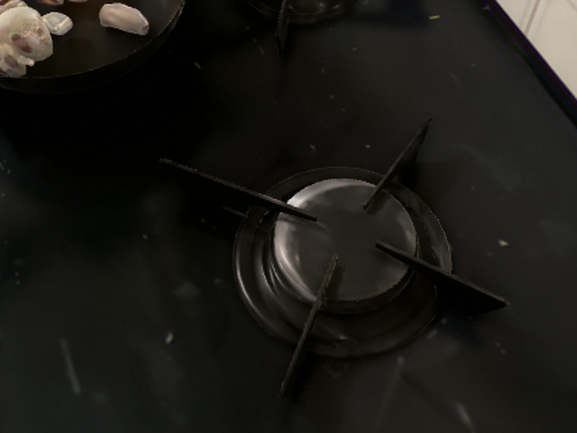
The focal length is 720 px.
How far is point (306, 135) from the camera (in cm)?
52.9
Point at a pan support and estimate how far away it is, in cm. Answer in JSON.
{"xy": [205, 183], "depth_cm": 46.5}
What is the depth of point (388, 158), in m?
0.52
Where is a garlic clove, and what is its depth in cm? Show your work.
Position in the image: (133, 16)
Edges: (99, 12), (147, 22)
Size in pixels = sqrt((147 - 99)**2 + (22 - 12)**2) = 49 px
True size ~ 3.3 cm
Depth = focal length * true size / size in pixels = 720 * 3.3 / 49 = 48.5 cm
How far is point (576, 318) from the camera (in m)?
0.46
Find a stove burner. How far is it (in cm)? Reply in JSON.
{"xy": [329, 305], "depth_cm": 43.4}
